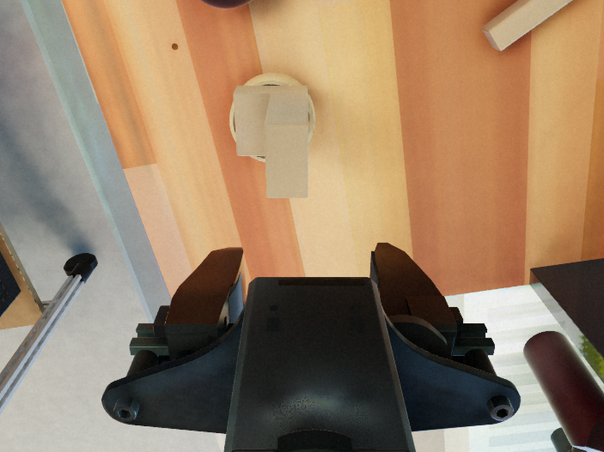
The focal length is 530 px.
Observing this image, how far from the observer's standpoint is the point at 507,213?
0.901 ft

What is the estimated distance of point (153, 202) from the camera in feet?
0.893

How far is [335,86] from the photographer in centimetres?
24.4

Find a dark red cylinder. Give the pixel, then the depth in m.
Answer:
(552, 352), 0.295 m

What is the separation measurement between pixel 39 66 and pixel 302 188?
28.59 inches

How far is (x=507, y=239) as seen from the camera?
28.2 centimetres

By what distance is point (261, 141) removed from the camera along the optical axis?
0.739 ft

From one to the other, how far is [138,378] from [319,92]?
16.2 centimetres

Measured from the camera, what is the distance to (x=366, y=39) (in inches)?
9.22

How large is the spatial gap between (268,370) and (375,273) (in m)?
0.081

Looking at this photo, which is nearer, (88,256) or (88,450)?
(88,256)

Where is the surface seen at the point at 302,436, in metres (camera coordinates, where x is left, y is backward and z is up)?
(0.000, -0.076, -0.030)

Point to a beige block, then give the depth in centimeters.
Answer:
(267,117), 18.6 centimeters

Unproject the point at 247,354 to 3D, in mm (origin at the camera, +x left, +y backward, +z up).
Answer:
(10, -94, -23)

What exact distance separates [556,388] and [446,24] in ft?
0.634

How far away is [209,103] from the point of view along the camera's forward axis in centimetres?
24.8

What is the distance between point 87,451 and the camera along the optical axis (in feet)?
3.794

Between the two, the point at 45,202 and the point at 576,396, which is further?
the point at 45,202

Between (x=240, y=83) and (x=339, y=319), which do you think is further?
(x=240, y=83)
